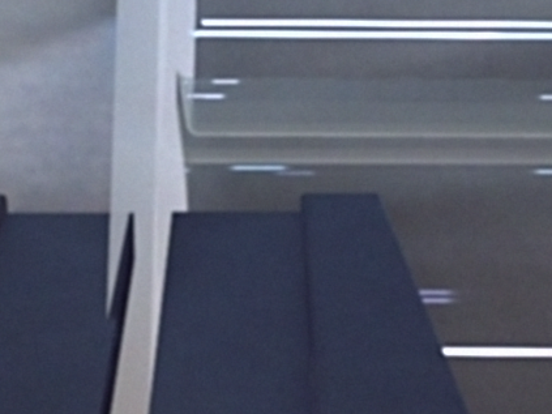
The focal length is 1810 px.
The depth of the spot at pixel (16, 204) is 15 cm.
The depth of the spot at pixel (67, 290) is 10 cm.
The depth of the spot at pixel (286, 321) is 9 cm.
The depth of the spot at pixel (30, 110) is 15 cm.
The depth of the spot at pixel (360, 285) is 9 cm.
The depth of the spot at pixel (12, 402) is 8 cm.
